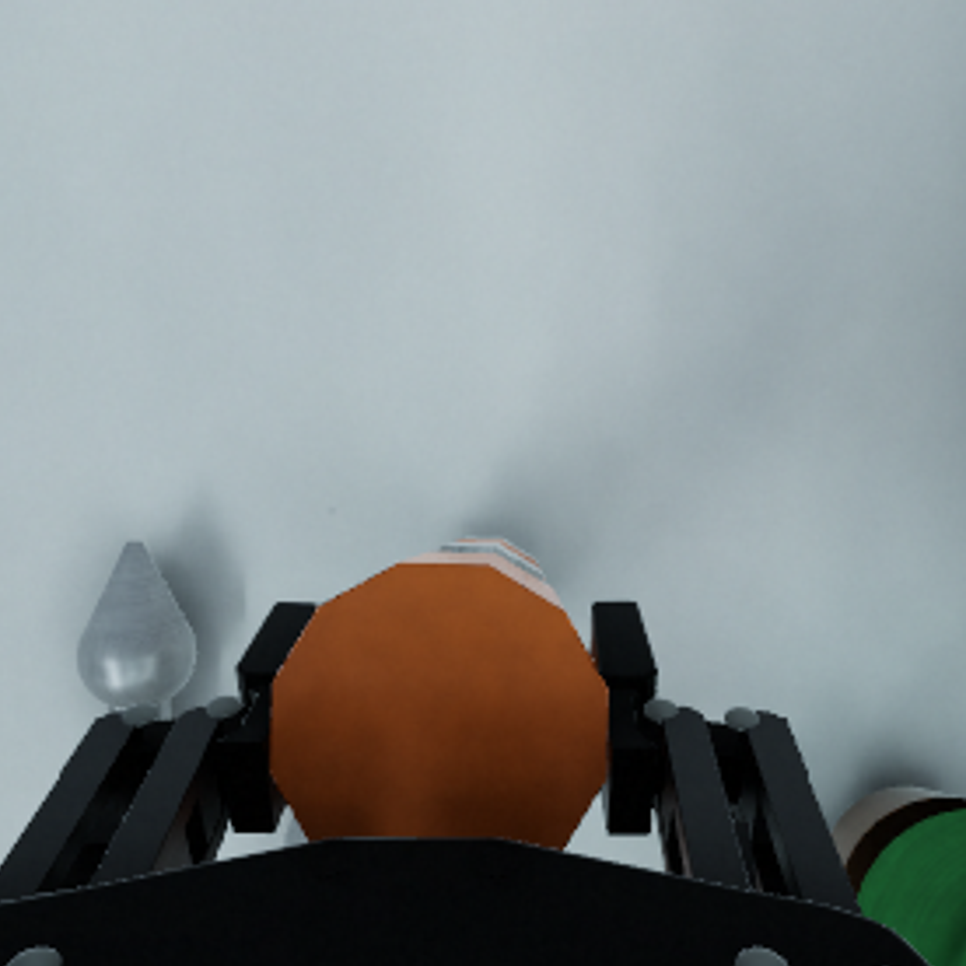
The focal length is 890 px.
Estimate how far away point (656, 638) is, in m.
0.28
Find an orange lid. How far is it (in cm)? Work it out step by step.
Position in the image: (449, 673)
Opposite edges: (273, 694), (608, 704)
Size in the image = sqrt((608 - 273)**2 + (704 - 694)**2) = 335 px
Physical size ~ 4.2 cm
Distance from the camera = focal length * physical size / size in the image = 890 * 4.2 / 335 = 11.2 cm
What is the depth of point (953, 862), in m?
0.22
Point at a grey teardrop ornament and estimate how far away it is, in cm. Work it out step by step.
Position in the image: (145, 666)
Opposite edges: (94, 612), (195, 660)
Size in the image = sqrt((195 - 94)**2 + (660 - 612)**2) = 112 px
Physical size ~ 3.1 cm
Distance from the camera = focal length * physical size / size in the image = 890 * 3.1 / 112 = 24.6 cm
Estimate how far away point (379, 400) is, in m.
0.28
